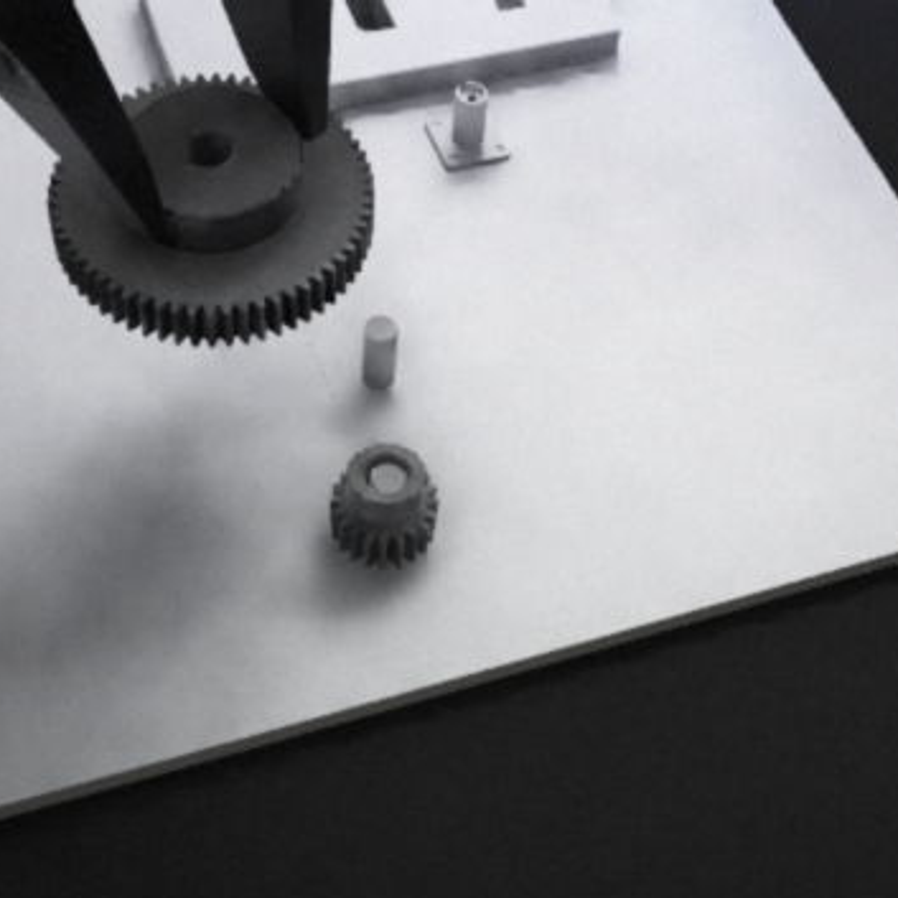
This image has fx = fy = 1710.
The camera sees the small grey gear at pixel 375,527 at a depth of 35.1 cm.
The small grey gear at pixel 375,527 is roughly 2.2 cm across.
